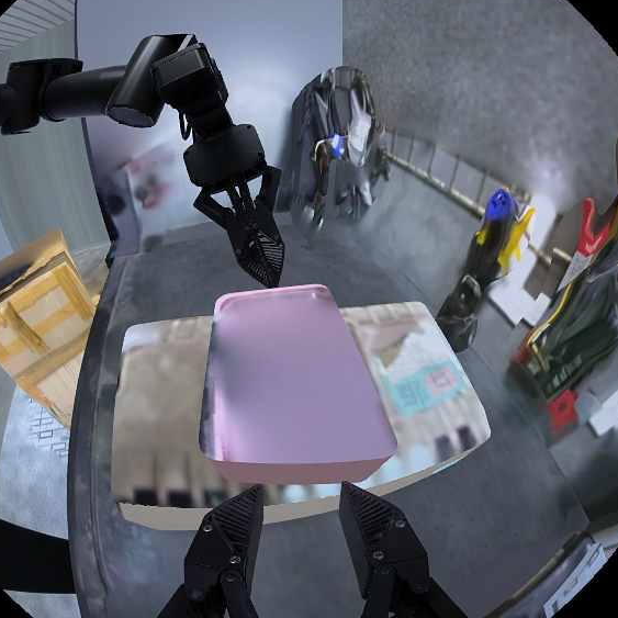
Operator: Looking at the image, is the pink box located at (349, 474) situated on the gripper's left or right?
(A) right
(B) left
Robot: (A) right
Operator: Must the end effector translate rightward to align with the spot at pixel (416, 445)?
(A) Yes
(B) No
Robot: (A) Yes
Operator: What depth does the camera see the pink box located at (349, 474) at?
(A) 169 millimeters
(B) 312 millimeters
Robot: (A) 169 millimeters
Operator: Report the pink box located at (349, 474)'s offset above or below the gripper's aim line in the gripper's own frame.
Robot: Up by 2 millimeters.
Operator: Should the TCP slide left or right to align with the spot at pixel (257, 370)?
(A) left
(B) right
Robot: (A) left
Operator: Along the gripper's own up/down axis, how far is the spot at pixel (228, 385) from the gripper's pointing line?
(A) down by 67 millimeters
(B) up by 67 millimeters
Robot: (B) up by 67 millimeters
Operator: so is the spot at pixel (228, 385) left of the tool tip or what
(A) Yes
(B) No
Robot: (A) Yes
Operator: How far away along the pointing direction is the spot at pixel (416, 445) from the gripper fingertips?
(A) 99 millimeters
(B) 66 millimeters
(C) 148 millimeters
Robot: (B) 66 millimeters
